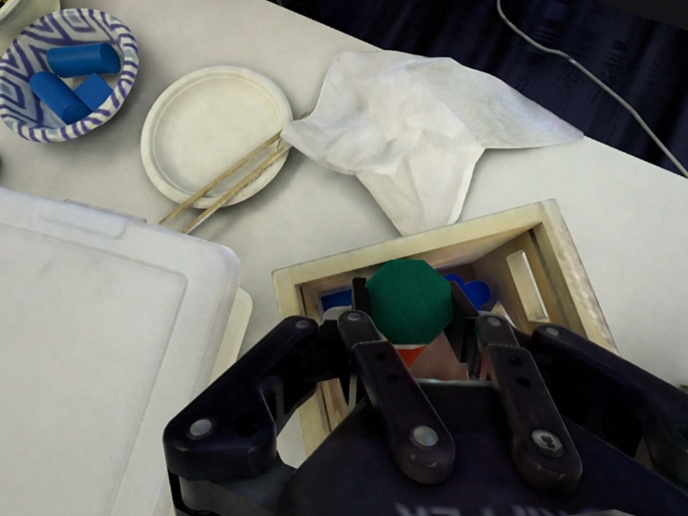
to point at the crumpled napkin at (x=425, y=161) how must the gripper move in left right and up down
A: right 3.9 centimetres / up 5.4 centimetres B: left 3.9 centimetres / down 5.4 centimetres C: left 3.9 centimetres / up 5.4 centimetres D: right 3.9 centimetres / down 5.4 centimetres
A
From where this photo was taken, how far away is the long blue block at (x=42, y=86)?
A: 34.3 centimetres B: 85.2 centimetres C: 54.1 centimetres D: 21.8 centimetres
A
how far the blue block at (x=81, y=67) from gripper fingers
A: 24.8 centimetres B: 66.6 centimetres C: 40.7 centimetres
C
